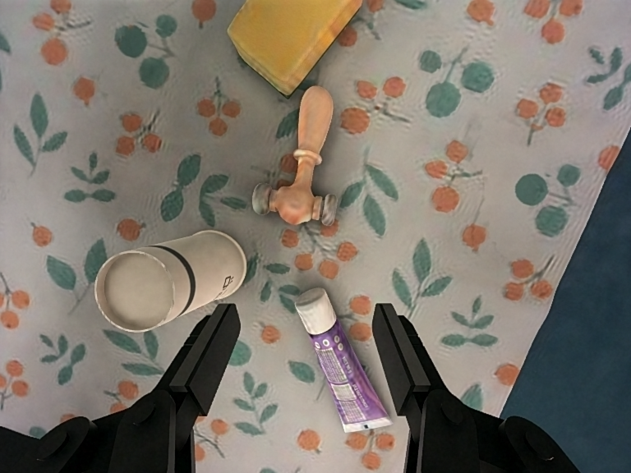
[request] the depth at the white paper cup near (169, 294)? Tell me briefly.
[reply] 123 millimeters or so.
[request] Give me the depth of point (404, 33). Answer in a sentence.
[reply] Point (404, 33) sits about 188 millimeters away.
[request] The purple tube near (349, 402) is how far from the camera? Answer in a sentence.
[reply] It's 186 millimeters away.
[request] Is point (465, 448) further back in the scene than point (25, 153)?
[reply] no
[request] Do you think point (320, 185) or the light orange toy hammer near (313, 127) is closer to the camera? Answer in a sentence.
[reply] That would be the light orange toy hammer near (313, 127).
